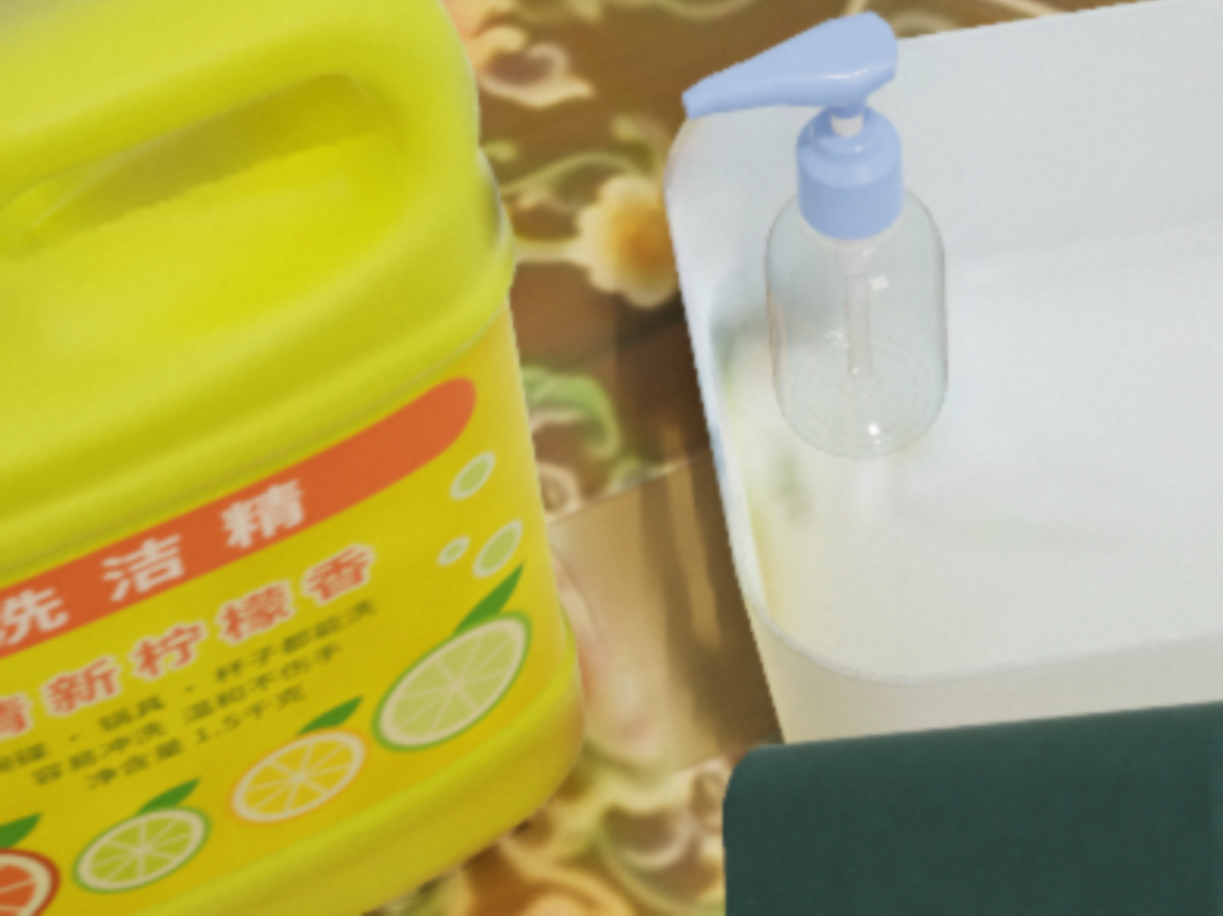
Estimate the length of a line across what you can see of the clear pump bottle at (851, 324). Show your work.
Actual span ≈ 3.5 cm
Edge pixels: (769, 330), (947, 319)
Span in the image = √((947 - 769)² + (330 - 319)²) = 178 px
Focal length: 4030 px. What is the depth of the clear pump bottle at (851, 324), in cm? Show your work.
Distance = focal length × actual span / span in the image = 4030 × 3.5 / 178 = 79.2 cm
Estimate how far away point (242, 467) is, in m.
0.62
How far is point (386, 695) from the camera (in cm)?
69.3
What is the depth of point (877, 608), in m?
0.78
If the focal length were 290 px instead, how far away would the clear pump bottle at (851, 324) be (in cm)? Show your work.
Distance = focal length × actual span / span in the image = 290 × 3.5 / 178 = 5.7 cm
